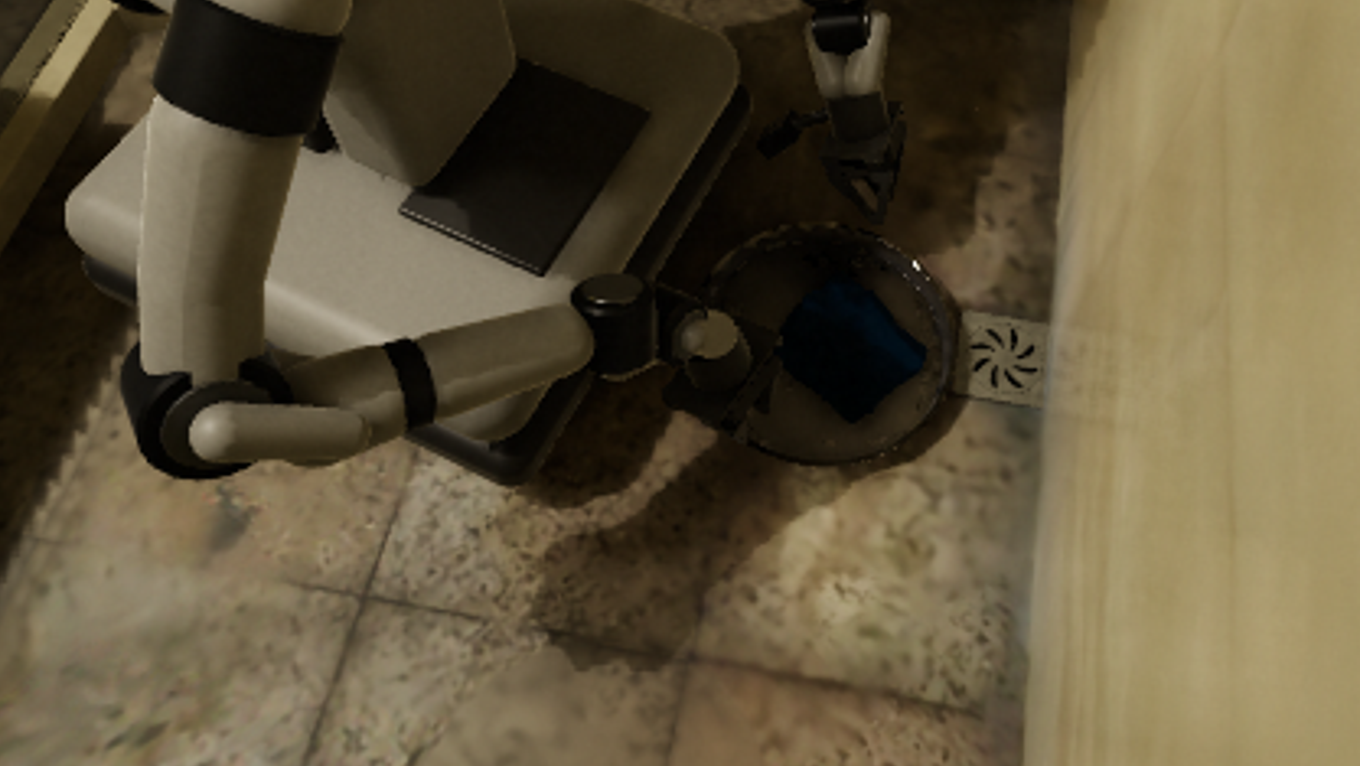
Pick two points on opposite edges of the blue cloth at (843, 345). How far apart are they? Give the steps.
True size ≈ 13.3 cm
Edge pixels: (802, 301), (889, 394)
Size in the image = sqrt((889 - 802)^2 + (394 - 301)^2) = 127 px
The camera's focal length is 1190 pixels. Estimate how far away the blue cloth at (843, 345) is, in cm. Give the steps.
Depth = focal length * true size / size in the image = 1190 * 13.3 / 127 = 124.6 cm
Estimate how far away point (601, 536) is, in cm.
111.3
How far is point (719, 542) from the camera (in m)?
1.115
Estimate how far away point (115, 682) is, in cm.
102.6
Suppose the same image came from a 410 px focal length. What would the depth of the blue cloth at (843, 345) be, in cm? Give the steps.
Depth = focal length * true size / size in the image = 410 * 13.3 / 127 = 42.9 cm
